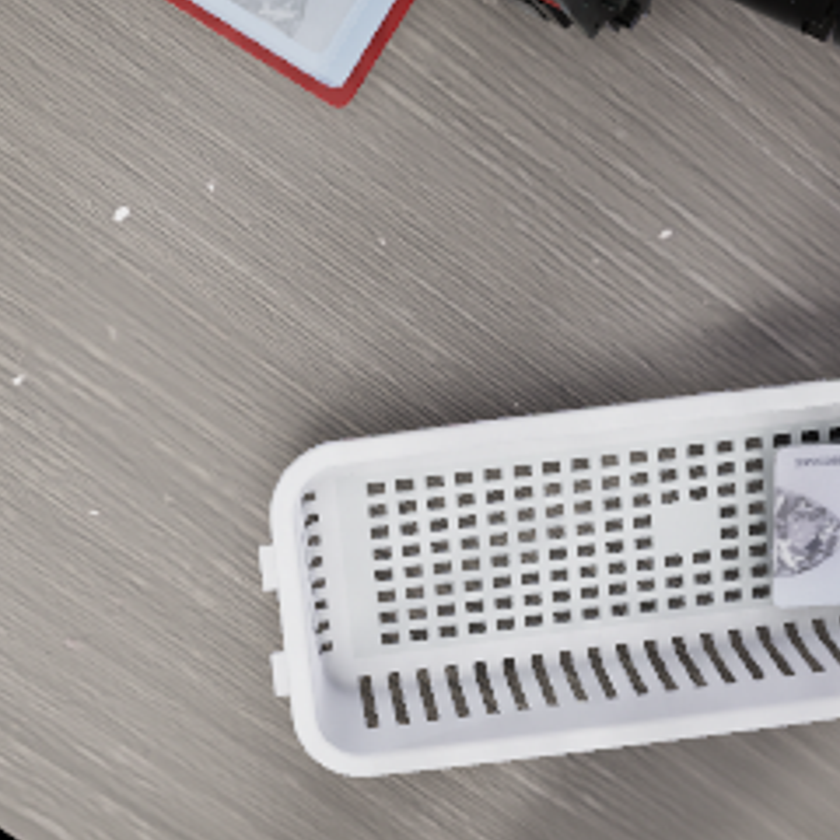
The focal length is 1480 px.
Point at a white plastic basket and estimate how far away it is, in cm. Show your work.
Location: (355, 628)
Endpoints: (611, 406), (653, 741)
Size in the image = sqrt((653 - 611)^2 + (741 - 406)^2) = 338 px
True size ≈ 10.8 cm
Depth = focal length * true size / size in the image = 1480 * 10.8 / 338 = 47.3 cm
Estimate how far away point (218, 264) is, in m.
0.466
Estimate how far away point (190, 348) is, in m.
0.471
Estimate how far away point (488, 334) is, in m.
0.477
